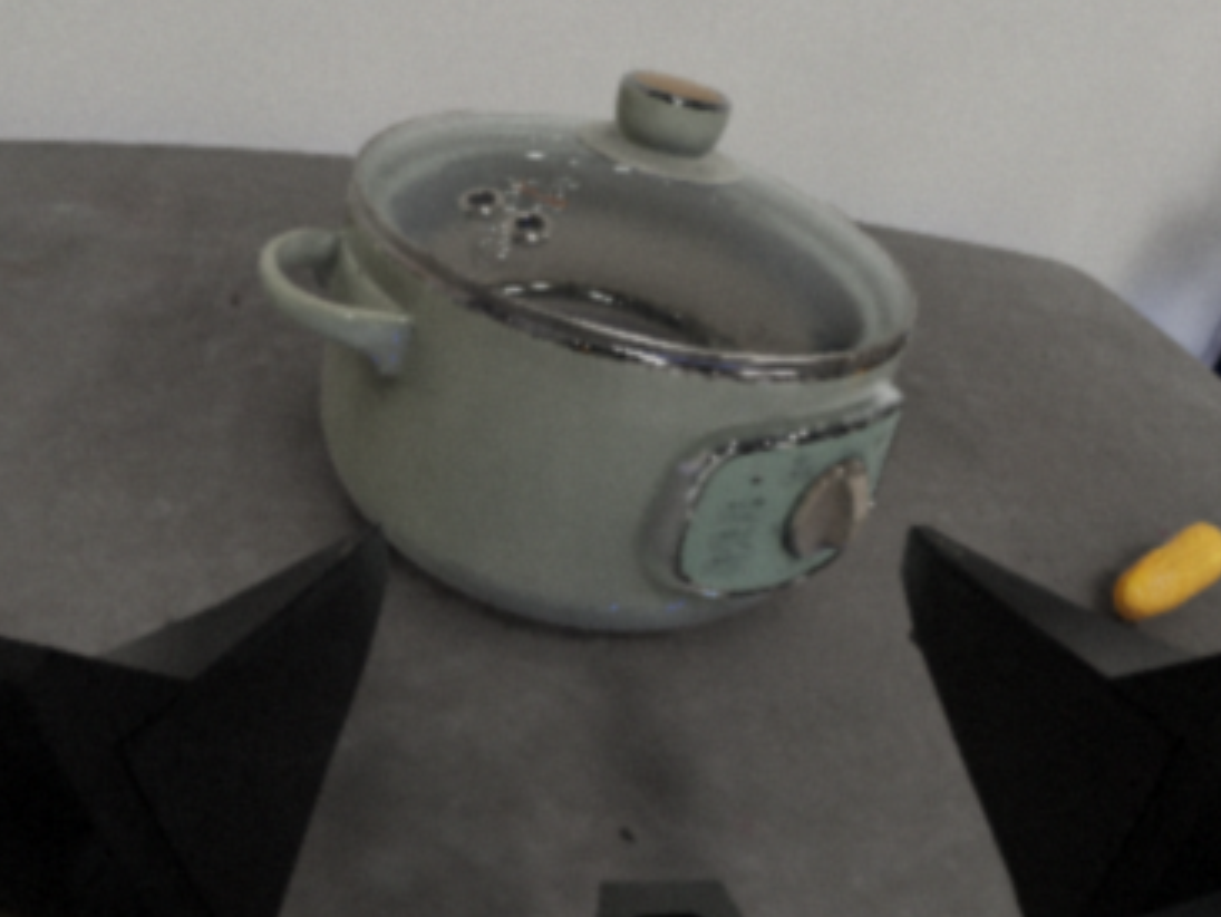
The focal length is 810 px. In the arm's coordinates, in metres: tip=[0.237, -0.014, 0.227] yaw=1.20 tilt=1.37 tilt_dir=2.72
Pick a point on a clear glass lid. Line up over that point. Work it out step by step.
Clear glass lid: pixel (764, 262)
Where the gripper would land: (519, 898)
Gap right in the image ≈ 0.044 m
Gap up in the image ≈ 0.152 m
Image right, in the arm's axes = (cos(yaw), sin(yaw)) = (cos(1.20), sin(1.20)) = (0.362, 0.932)
Image up, in the arm's axes = (-sin(yaw), cos(yaw)) = (-0.932, 0.362)
Move = gap right × image right + gap up × image up = 0.044 × (0.362, 0.932) + 0.152 × (-0.932, 0.362) = (-0.126, 0.096) m
Target = tip + move = (0.237, -0.014) + (-0.126, 0.096) = (0.111, 0.082) m
Distance to move = √((-0.126)² + 0.096²) = 0.158 m
Lined up already (within 0.02 m)? 0.158 ≥ 0.02, so no
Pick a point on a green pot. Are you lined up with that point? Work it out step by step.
Green pot: pixel (577, 503)
Where the gripper would land: (519, 898)
Gap right in the image ≈ -0.003 m
Gap up in the image ≈ 0.098 m
Image right, in the arm's axes = (cos(yaw), sin(yaw)) = (cos(1.20), sin(1.20)) = (0.362, 0.932)
Image up, in the arm's axes = (-sin(yaw), cos(yaw)) = (-0.932, 0.362)
Move = gap right × image right + gap up × image up = -0.003 × (0.362, 0.932) + 0.098 × (-0.932, 0.362) = (-0.092, 0.033) m
Target = tip + move = (0.237, -0.014) + (-0.092, 0.033) = (0.145, 0.019) m
Distance to move = √((-0.092)² + 0.033²) = 0.098 m
Lined up (within 0.02 m)? 0.098 ≥ 0.02, so no
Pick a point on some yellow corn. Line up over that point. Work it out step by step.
Yellow corn: pixel (1149, 580)
Where the gripper would land: (519, 898)
Gap right in the image ≈ 0.320 m
Gap up in the image ≈ 0.163 m
Image right, in the arm's axes = (cos(yaw), sin(yaw)) = (cos(1.20), sin(1.20)) = (0.362, 0.932)
Image up, in the arm's axes = (-sin(yaw), cos(yaw)) = (-0.932, 0.362)
Move = gap right × image right + gap up × image up = 0.320 × (0.362, 0.932) + 0.163 × (-0.932, 0.362) = (-0.036, 0.357) m
Target = tip + move = (0.237, -0.014) + (-0.036, 0.357) = (0.201, 0.343) m
Distance to move = √((-0.036)² + 0.357²) = 0.359 m
Lined up already (within 0.02 m)? 0.359 ≥ 0.02, so no
